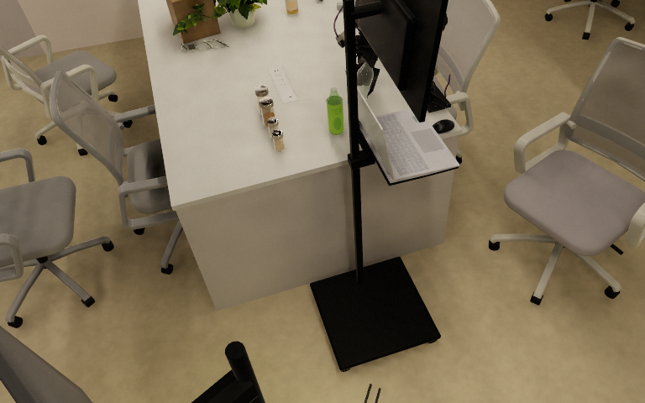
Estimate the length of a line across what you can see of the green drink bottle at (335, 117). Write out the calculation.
True size ≈ 20.3 cm
Edges: (333, 87), (337, 135)
Size in pixels = √((337 − 333)² + (135 − 87)²) = 48 px
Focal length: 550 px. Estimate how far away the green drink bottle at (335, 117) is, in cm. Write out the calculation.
Depth = focal length × true size / size in pixels = 550 × 20.3 / 48 = 232.6 cm
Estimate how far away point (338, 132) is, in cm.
222.2
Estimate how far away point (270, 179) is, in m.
2.093
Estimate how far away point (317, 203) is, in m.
2.270
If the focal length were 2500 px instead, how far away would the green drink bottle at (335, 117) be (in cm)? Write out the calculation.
Depth = focal length × true size / size in pixels = 2500 × 20.3 / 48 = 1057.3 cm
